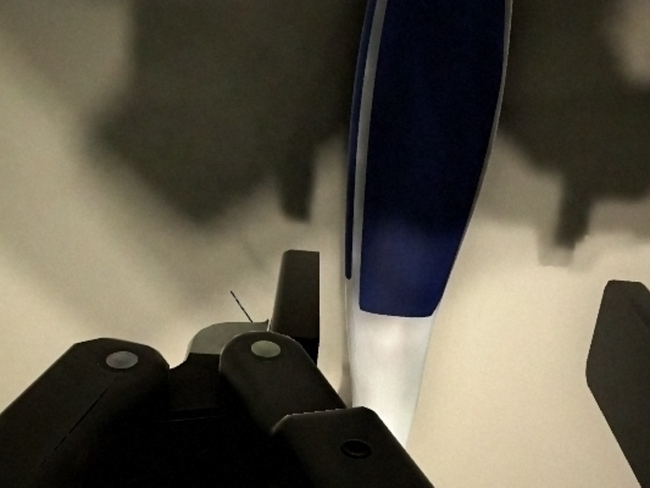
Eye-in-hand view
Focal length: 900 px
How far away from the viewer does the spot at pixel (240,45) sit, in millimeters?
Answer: 185 millimeters
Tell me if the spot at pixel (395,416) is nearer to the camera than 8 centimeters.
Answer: nope
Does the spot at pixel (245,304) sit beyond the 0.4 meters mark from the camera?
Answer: nope
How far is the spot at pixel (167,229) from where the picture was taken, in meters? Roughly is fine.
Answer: 0.20 meters
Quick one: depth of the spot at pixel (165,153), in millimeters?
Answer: 194 millimeters
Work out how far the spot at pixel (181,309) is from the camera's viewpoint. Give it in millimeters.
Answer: 207 millimeters
